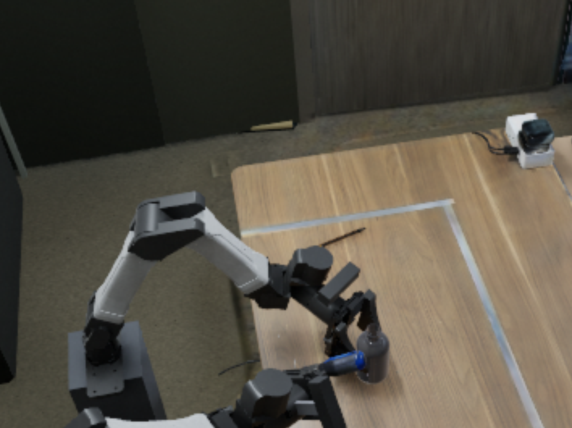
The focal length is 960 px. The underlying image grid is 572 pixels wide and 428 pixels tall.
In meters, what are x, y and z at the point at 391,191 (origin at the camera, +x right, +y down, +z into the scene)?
(0.240, -0.051, 2.171)

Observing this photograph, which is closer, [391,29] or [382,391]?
[382,391]

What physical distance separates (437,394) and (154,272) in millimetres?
1629

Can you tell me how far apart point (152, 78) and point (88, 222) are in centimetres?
55.7

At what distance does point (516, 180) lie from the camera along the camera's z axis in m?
2.17

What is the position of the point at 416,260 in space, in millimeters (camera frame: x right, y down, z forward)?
(274, 99, 2020)

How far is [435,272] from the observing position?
199.4cm

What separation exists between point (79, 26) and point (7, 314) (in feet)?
3.20

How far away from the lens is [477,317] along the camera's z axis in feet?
6.24

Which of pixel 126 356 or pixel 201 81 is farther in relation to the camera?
pixel 201 81

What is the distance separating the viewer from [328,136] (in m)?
3.66

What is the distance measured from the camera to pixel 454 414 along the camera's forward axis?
1752 mm

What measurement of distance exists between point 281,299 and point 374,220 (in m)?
0.43

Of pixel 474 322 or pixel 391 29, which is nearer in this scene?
pixel 474 322

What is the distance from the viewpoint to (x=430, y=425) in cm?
174.0

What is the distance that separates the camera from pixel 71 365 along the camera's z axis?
190.0 centimetres

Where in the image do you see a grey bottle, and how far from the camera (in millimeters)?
(370,341), 1730 millimeters

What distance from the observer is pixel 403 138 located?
362.0 centimetres
